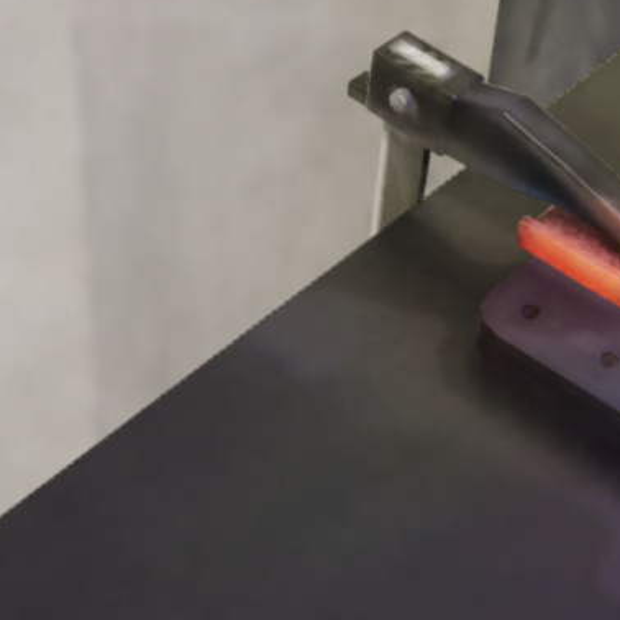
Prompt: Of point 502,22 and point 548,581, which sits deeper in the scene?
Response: Point 502,22 is deeper.

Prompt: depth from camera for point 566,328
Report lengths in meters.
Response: I'd say 0.490 m.

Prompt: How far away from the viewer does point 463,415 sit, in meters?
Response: I'd estimate 0.483 m.

